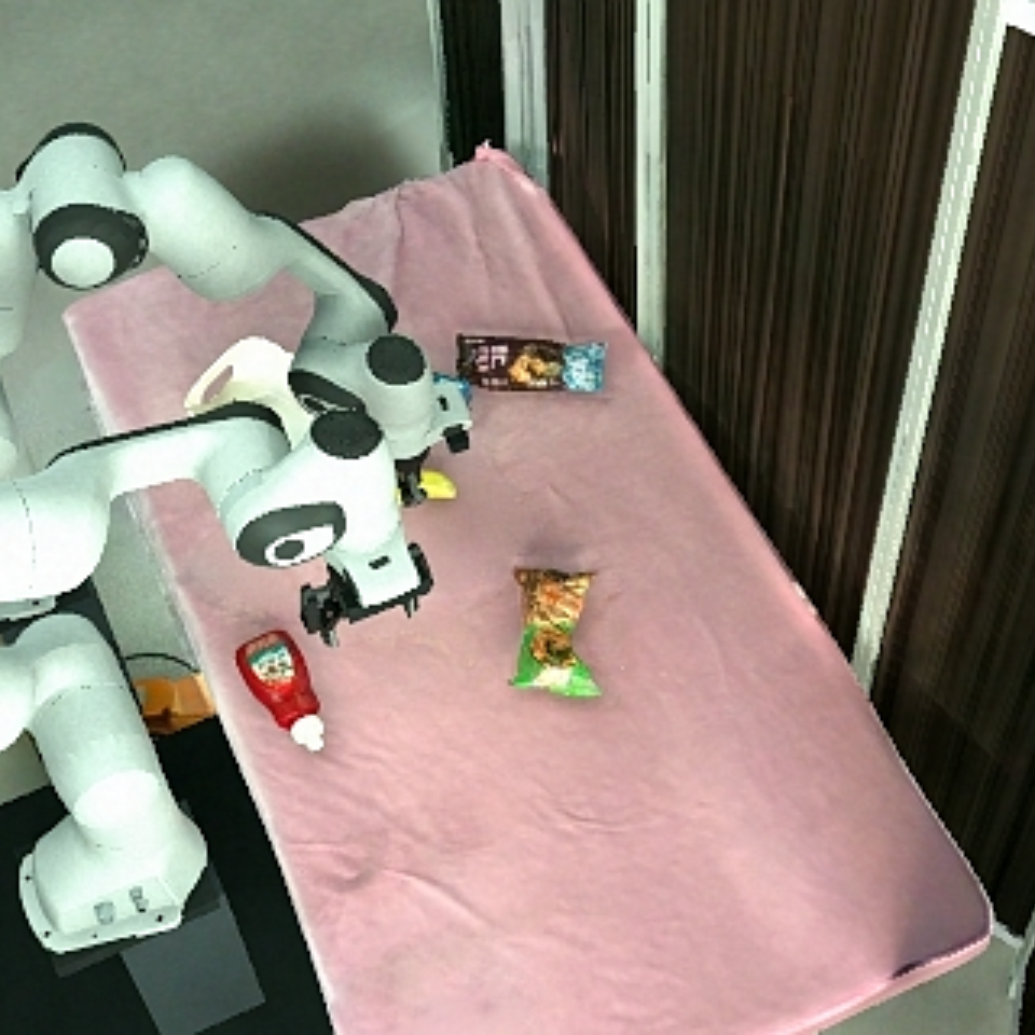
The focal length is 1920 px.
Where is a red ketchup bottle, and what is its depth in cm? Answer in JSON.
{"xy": [276, 654], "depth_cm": 241.9}
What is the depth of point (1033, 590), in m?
2.19
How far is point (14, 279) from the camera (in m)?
2.13
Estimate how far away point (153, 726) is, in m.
3.23
